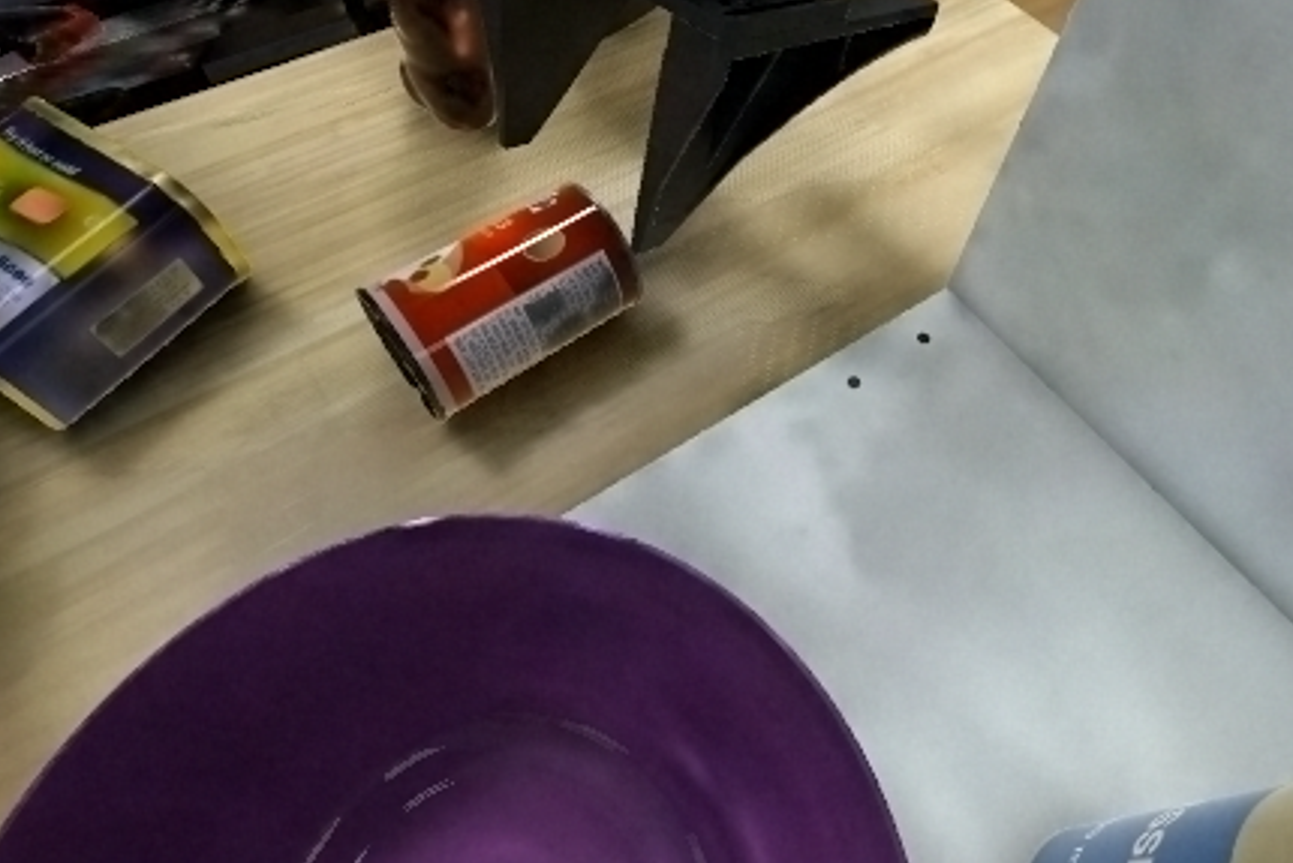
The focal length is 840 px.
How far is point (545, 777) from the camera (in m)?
0.204
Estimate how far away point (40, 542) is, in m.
0.273
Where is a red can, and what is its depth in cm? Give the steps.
Location: (494, 296)
Endpoints: (394, 359), (615, 224)
Span in the image = sqrt((615 - 394)**2 + (359 - 224)**2) = 259 px
Physical span ~ 9.5 cm
Distance = focal length * physical span / span in the image = 840 * 9.5 / 259 = 30.8 cm
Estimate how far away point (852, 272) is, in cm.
35.1
